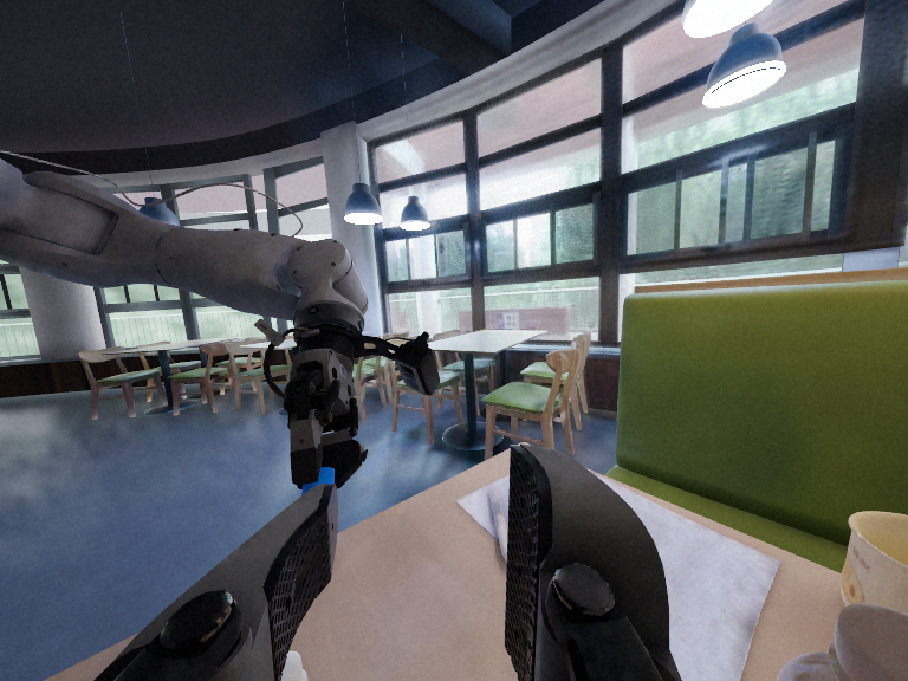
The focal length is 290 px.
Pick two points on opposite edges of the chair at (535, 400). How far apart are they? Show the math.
Real span ≈ 52.6 cm
Opposite edges: (487, 403), (568, 399)
Apparent span = √((568 − 487)² + (403 − 399)²) = 81 px
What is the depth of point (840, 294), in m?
0.633
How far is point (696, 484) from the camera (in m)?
0.822
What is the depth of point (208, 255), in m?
0.347
